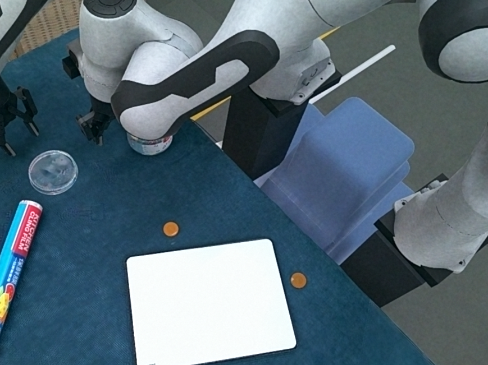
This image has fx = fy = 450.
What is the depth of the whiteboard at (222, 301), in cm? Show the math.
Actual size: about 30.5 cm
Edges: (130, 316), (285, 291)
Size in pixels = sqrt((285 - 130)^2 + (316 - 291)^2) = 157 px
Depth = focal length * actual size / size in pixels = 450 * 30.5 / 157 = 87.4 cm
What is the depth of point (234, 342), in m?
0.84
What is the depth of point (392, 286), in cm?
101.8
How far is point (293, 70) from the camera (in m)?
1.00
